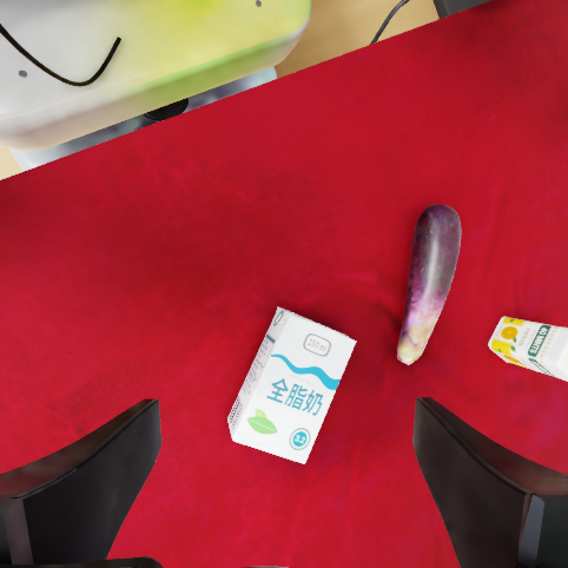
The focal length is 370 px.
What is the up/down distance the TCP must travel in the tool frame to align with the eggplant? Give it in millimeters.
up 15 millimetres
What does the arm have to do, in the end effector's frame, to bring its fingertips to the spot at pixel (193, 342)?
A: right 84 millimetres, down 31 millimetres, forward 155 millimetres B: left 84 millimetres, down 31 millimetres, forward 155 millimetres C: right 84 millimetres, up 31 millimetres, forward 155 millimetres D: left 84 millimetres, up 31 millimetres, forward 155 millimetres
B
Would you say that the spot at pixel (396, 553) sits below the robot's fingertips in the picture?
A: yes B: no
A
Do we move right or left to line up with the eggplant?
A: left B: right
B
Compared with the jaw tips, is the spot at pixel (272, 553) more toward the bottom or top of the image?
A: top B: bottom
B
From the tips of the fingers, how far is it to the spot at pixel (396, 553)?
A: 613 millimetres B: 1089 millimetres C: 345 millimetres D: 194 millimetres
C
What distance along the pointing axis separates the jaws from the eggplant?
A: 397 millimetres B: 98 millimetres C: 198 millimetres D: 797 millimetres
C
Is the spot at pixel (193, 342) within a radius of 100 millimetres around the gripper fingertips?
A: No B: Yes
A
